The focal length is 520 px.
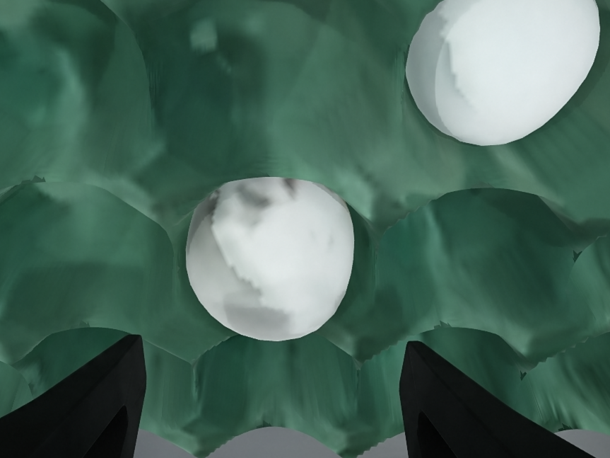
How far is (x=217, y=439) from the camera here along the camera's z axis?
0.17 meters

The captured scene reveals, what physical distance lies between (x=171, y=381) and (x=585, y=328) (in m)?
0.13

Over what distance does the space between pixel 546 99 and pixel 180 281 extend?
0.318 ft

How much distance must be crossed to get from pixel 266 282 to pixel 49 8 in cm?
8.9

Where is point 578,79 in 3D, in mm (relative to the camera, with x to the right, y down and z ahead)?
(58, -32, 114)

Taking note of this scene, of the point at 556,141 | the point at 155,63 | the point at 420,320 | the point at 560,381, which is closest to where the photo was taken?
the point at 155,63

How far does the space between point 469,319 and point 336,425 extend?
0.06 meters

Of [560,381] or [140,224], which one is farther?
[560,381]

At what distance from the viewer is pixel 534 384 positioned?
19.2 cm

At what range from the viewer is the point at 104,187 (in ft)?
0.38

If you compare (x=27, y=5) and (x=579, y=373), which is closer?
(x=27, y=5)

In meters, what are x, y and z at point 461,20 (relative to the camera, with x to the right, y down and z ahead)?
(0.032, -0.043, 0.109)

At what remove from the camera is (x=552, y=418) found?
18.4 cm

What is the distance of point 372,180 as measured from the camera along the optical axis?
11.8cm

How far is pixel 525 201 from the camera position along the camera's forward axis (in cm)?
15.5

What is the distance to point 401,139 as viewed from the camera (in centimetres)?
11.3

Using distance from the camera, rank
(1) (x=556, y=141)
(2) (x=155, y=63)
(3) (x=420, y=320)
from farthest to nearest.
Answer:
(3) (x=420, y=320)
(1) (x=556, y=141)
(2) (x=155, y=63)

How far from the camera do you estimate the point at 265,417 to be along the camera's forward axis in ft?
0.58

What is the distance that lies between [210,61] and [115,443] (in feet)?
0.30

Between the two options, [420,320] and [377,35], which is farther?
[420,320]

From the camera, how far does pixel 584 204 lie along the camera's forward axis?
12.3 cm

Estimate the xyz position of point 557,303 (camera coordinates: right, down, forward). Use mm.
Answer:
(68, 20, 144)
